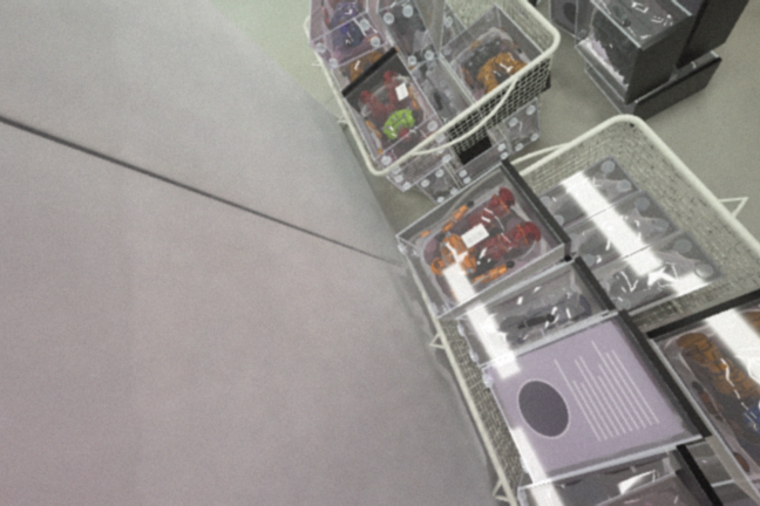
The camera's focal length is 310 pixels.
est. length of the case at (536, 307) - 11 cm.
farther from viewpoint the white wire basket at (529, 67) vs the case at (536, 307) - The white wire basket.
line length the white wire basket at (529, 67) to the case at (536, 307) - 24 cm.
